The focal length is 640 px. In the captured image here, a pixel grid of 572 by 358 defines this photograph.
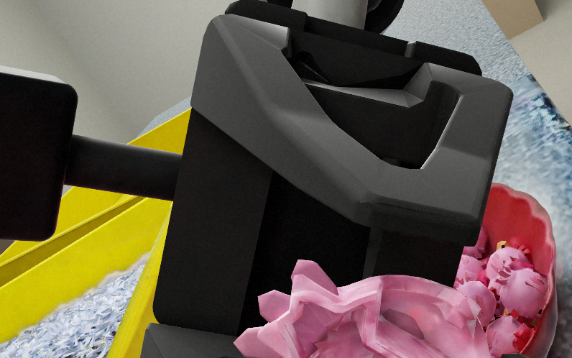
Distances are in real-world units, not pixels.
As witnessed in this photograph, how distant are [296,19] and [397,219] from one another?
0.09 metres

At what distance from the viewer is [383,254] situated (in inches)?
5.87

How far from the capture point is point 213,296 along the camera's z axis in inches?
5.88

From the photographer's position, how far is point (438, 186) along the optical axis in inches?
3.15

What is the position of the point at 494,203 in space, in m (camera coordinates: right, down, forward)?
(0.150, 0.018, 0.452)

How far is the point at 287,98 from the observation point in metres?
0.10

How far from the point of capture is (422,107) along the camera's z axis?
129 millimetres

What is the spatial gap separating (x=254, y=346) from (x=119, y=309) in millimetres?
780

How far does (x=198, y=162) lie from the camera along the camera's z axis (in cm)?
14.4

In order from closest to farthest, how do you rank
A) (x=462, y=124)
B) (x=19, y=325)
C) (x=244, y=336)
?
1. (x=244, y=336)
2. (x=462, y=124)
3. (x=19, y=325)

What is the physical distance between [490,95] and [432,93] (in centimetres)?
1.2

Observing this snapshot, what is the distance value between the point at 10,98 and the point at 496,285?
31.5 cm

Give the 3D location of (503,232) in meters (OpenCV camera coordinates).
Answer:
(0.155, 0.038, 0.446)

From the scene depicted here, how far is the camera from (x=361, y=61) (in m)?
0.14

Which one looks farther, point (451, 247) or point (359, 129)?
point (451, 247)

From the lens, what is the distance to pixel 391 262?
0.15 meters

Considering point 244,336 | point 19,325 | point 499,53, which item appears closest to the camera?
point 244,336

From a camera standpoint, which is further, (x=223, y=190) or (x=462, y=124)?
(x=223, y=190)

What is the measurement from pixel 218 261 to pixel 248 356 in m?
0.07

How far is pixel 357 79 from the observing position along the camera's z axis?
0.14 metres

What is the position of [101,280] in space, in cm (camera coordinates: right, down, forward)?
(-25.6, 14.3, 92.8)

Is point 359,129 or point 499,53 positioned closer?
point 359,129

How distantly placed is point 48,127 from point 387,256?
0.09 meters
